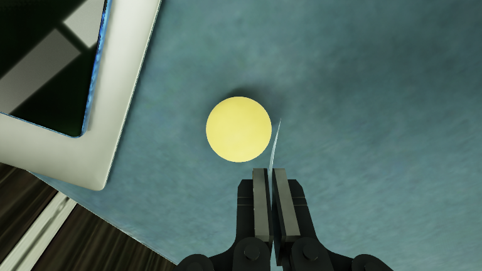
How far must the jaws travel forward to reach the level of the yellow ball? No need to be exact.

about 6 centimetres

Whether the yellow ball is to the gripper's right.

no

